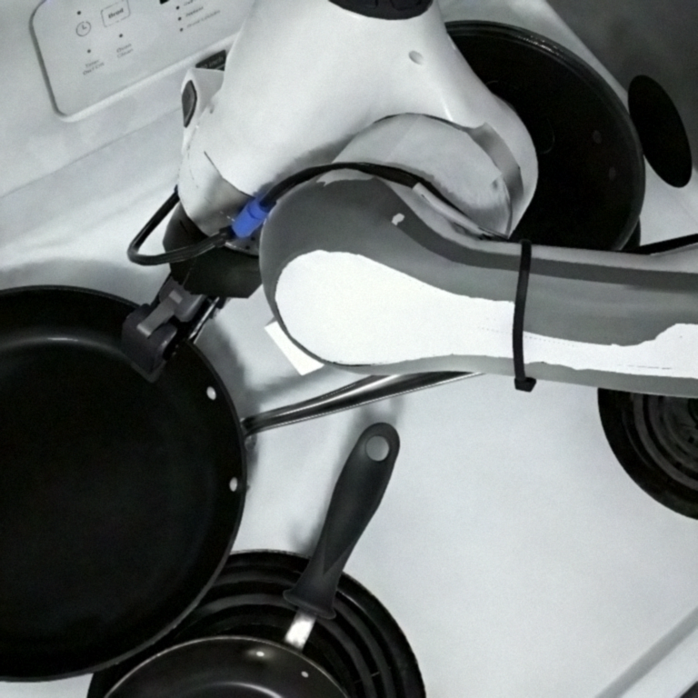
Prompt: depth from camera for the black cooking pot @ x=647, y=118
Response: 834 mm

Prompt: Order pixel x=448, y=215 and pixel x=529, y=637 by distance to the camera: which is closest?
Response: pixel x=448, y=215

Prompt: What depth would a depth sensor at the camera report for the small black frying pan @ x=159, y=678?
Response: 708 mm

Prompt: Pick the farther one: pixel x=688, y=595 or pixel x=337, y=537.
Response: pixel x=688, y=595

